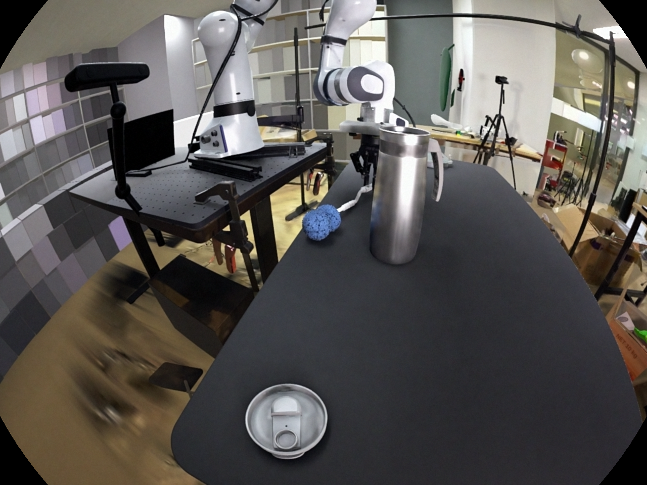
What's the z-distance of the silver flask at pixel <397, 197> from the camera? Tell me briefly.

Somewhere near 37.5 cm.

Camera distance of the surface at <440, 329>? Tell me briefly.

Depth: 32.0 cm.

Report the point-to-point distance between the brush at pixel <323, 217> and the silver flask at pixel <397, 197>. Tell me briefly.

I'd say 15.9 cm.

